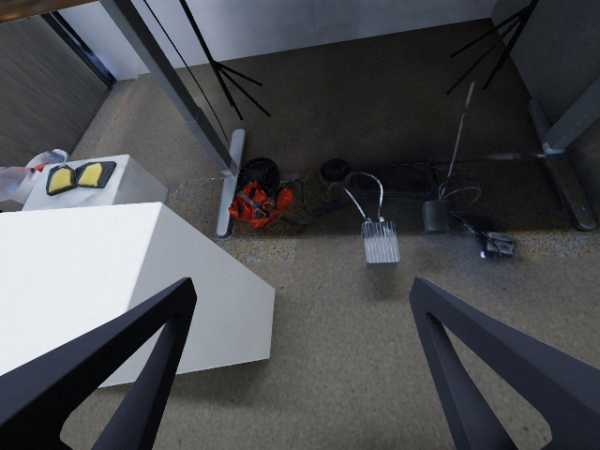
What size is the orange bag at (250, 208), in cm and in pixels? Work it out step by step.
True size ≈ 19.0 cm
Edge pixels: (239, 191), (262, 226)
Size in pixels = √((262 - 239)² + (226 - 191)²) = 42 px
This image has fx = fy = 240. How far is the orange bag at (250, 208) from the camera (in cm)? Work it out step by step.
Depth = focal length × true size / size in pixels = 240 × 19.0 / 42 = 108.6 cm
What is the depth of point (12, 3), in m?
0.318
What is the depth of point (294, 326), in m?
0.896
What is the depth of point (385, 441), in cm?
71.4
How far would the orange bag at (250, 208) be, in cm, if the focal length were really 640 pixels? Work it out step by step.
Depth = focal length × true size / size in pixels = 640 × 19.0 / 42 = 289.5 cm
